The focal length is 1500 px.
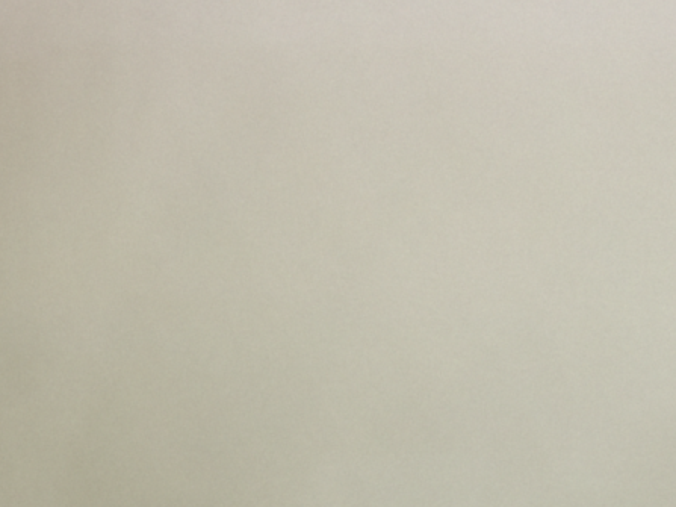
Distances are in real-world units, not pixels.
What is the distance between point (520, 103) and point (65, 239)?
27mm

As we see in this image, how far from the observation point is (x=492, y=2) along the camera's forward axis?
8.7 cm

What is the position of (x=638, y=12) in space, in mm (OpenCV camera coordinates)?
(17, -14, 87)

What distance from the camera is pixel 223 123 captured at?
8.4 cm

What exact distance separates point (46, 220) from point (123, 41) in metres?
0.011

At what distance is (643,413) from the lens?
8.3 cm

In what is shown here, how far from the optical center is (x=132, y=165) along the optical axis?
0.083m

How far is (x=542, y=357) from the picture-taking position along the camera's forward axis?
3.28 inches

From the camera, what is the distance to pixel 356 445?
8.1 cm

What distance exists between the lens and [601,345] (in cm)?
8.4

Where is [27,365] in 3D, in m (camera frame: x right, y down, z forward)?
(-0.017, 0.006, 0.081)

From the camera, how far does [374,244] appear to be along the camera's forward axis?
0.084 metres

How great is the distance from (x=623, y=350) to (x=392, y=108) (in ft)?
0.061

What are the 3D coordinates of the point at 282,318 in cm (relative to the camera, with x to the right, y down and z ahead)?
(-0.3, 0.4, 8.2)

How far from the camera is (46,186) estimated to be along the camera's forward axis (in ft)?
0.271
